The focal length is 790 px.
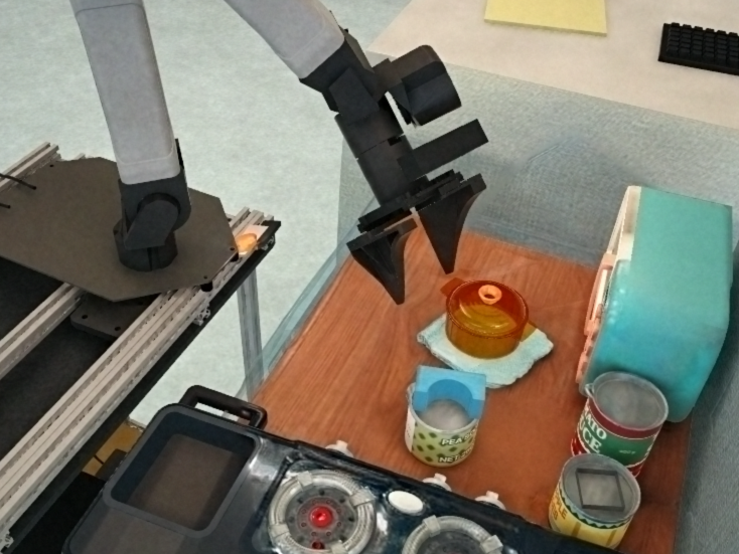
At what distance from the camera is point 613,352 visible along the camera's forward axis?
731 mm

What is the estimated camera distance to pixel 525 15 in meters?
1.397

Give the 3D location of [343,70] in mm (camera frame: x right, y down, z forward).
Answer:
(-24, -191, 734)

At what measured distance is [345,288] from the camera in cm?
92.3

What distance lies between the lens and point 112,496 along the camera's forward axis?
26.31 inches

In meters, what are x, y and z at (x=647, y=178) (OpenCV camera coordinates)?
(0.346, -0.123, 0.989)

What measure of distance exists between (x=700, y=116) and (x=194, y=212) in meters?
0.761

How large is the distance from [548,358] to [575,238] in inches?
10.10

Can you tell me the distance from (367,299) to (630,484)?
35.5 cm

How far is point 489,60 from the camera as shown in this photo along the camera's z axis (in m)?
1.284

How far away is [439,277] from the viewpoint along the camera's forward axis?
0.943 metres

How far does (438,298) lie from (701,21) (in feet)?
2.855

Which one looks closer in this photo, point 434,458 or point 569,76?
point 434,458

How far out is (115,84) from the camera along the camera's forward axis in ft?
2.269

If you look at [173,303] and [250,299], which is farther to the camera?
[250,299]

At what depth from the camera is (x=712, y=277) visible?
728mm

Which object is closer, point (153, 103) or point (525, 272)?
point (153, 103)
